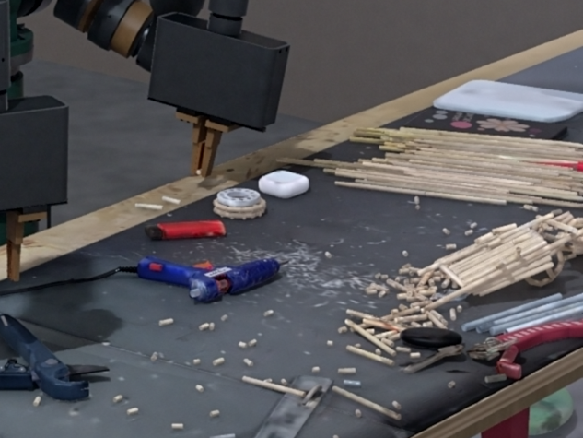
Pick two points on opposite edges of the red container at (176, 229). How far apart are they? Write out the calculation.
Physical size ≈ 8.2 cm
Edge pixels: (144, 232), (224, 227)
Apparent size = √((224 − 144)² + (232 − 227)²) = 80 px
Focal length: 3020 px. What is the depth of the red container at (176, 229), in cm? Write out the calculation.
Distance = focal length × physical size ÷ apparent size = 3020 × 8.2 ÷ 80 = 309.5 cm
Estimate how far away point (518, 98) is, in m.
3.55
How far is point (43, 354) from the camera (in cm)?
271.5
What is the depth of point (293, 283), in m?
2.95
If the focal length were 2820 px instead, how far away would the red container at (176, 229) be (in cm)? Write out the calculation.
Distance = focal length × physical size ÷ apparent size = 2820 × 8.2 ÷ 80 = 289.0 cm
